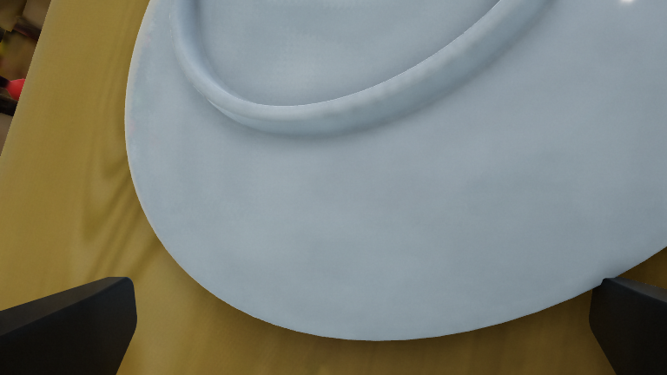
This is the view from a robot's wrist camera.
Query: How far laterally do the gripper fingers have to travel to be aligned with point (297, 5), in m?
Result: Left 0.015 metres.
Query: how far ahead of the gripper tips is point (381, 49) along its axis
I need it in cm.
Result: 2.8 centimetres.
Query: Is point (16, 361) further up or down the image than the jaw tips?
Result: Down.
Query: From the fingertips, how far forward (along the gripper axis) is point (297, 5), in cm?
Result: 4.9 centimetres.
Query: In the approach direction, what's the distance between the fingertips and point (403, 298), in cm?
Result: 0.8 centimetres.
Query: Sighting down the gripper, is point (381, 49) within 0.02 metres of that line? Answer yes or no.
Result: No.
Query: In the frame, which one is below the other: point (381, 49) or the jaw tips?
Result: The jaw tips.
